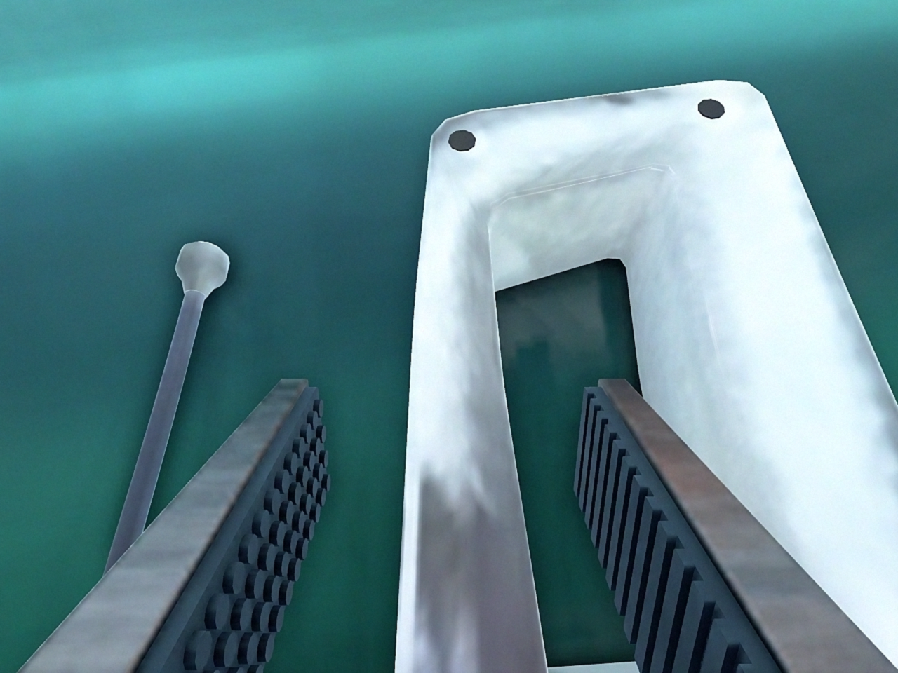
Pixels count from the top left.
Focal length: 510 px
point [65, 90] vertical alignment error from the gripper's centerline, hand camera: up 6.8 centimeters
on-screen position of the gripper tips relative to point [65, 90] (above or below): below
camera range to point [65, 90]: 17.4 centimeters
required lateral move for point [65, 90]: left
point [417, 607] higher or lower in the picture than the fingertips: lower
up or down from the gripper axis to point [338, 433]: down
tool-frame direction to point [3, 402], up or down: down
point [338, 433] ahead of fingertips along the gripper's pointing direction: 3.0 centimeters
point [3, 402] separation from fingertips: 12.2 centimeters
